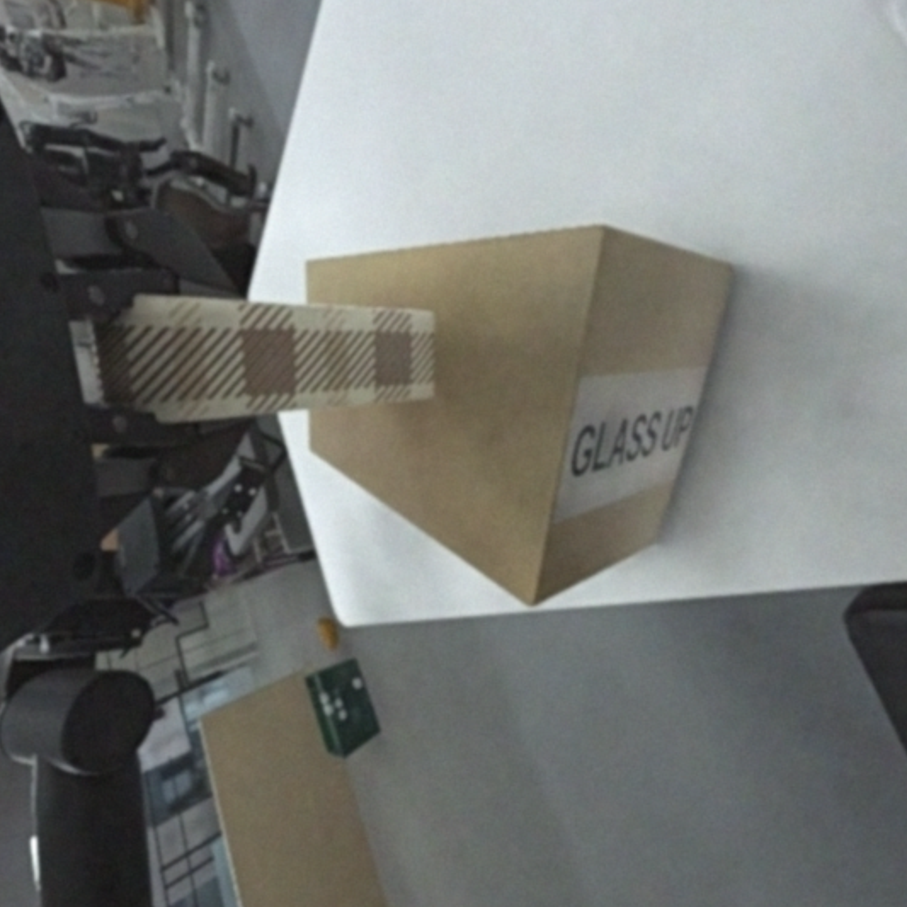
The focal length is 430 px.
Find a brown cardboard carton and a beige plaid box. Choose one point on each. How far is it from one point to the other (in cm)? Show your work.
Brown cardboard carton: at (530, 327), depth ≈ 15.3 cm
Beige plaid box: at (182, 351), depth ≈ 10.9 cm
Difference in the image plane ≈ 10.5 cm
Depth difference = 15.3 − 10.9 = 4.4 cm
Straight-line distance = √(difference in the image plane² + depth difference²) = √(10.5² + 4.4²) = 11.4 cm
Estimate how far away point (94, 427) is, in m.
0.091
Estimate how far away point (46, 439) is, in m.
0.066
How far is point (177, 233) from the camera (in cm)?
11.7
